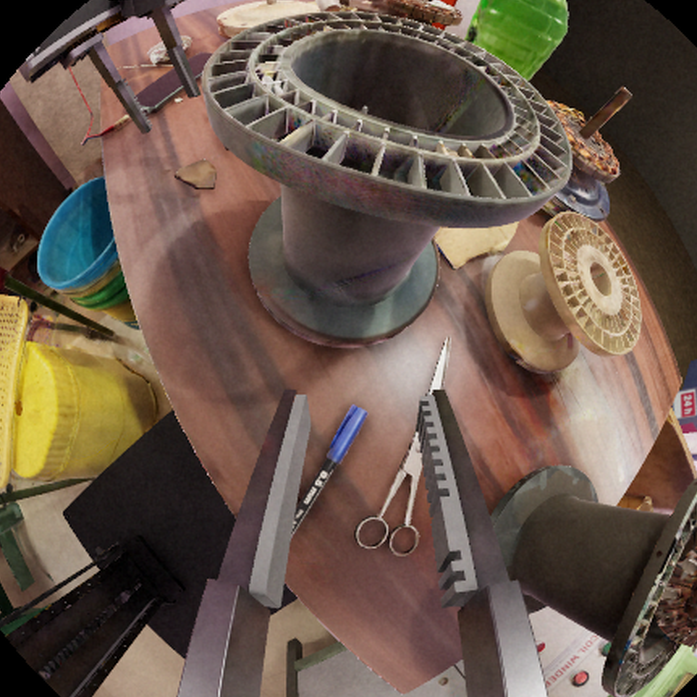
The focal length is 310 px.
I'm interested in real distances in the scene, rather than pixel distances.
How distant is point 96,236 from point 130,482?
0.60m

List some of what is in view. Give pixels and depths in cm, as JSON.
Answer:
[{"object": "dark grey spool", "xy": [587, 561], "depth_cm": 12.7}, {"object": "yellow stool", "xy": [73, 424], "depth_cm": 49.9}, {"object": "yellow mesh chair", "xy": [16, 308], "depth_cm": 44.2}, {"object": "marker pen", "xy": [321, 477], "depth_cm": 20.4}, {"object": "large grey flanged cylinder", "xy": [353, 248], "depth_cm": 15.1}, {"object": "beige spool", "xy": [537, 335], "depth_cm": 24.8}]

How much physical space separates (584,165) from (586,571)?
37.7cm

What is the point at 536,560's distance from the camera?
171 mm

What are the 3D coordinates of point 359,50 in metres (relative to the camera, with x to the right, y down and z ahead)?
(0.003, -0.154, 0.111)

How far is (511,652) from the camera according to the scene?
2.4cm

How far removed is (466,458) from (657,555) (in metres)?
0.14

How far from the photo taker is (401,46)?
4.23 inches

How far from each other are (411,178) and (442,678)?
833 mm

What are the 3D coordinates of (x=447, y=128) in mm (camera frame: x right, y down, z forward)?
(54, -127, 143)

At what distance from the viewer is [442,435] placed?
6.9 cm

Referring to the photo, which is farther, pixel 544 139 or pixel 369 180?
pixel 544 139

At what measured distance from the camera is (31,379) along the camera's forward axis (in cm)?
44.8

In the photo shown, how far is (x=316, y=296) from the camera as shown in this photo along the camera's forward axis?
222 millimetres

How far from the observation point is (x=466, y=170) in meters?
0.08

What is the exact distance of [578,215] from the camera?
7.94 inches

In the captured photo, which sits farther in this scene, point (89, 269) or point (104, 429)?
point (104, 429)

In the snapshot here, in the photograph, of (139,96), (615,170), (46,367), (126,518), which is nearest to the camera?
(615,170)
